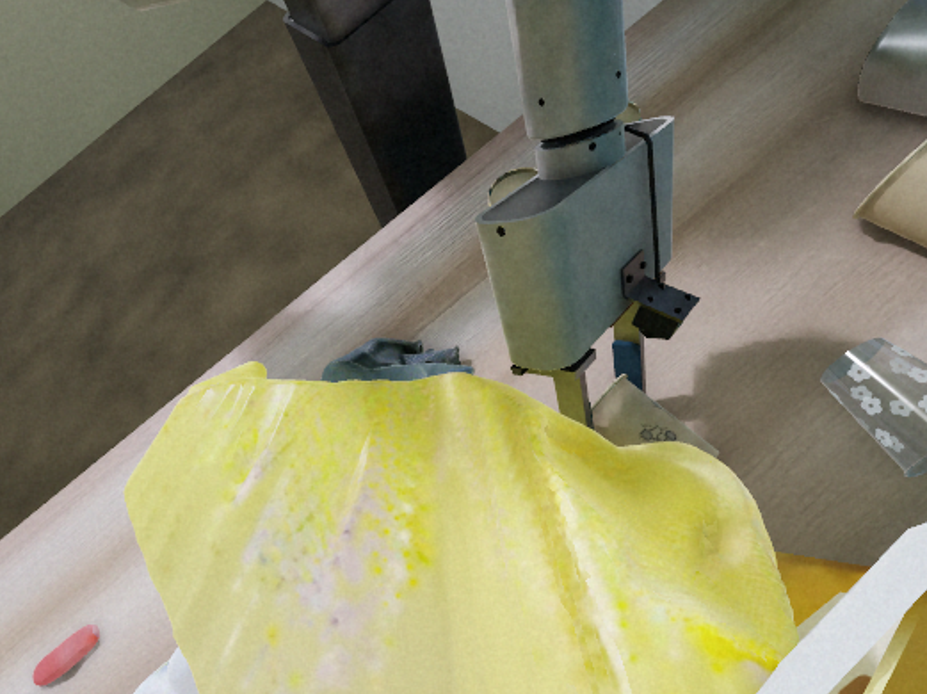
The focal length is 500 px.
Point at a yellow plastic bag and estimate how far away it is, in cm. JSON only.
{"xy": [566, 579], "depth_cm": 16.3}
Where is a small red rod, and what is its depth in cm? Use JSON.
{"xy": [73, 643], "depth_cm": 49.3}
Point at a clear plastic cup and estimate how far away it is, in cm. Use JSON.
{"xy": [913, 435], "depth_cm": 31.0}
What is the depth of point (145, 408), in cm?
168.2
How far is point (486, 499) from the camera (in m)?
0.203
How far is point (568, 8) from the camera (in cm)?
22.6
